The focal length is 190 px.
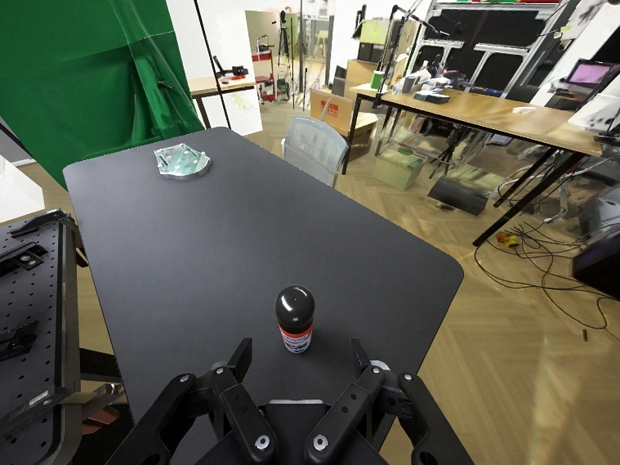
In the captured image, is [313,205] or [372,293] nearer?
[372,293]

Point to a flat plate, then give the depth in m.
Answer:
[195,166], 0.736 m

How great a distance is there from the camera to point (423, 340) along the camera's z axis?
373mm

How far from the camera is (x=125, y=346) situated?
0.350m

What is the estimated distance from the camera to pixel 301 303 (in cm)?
22.2

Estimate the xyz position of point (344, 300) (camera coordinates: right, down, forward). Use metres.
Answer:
(0.077, 0.153, 0.422)

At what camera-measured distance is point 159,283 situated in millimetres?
435

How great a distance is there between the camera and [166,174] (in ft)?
2.293

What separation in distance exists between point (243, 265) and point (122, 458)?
41.1 cm

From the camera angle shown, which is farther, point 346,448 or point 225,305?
point 225,305

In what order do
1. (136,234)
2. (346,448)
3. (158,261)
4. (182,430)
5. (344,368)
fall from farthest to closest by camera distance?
(136,234)
(158,261)
(344,368)
(182,430)
(346,448)

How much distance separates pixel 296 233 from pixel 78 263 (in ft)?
2.357

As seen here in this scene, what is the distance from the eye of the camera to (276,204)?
63.1 centimetres

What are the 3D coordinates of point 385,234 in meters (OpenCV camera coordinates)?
(0.225, 0.005, 0.559)

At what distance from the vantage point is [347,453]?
7.7cm

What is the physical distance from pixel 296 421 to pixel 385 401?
0.057 metres

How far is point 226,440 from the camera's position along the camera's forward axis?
0.270 feet

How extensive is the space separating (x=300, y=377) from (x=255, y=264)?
258 millimetres
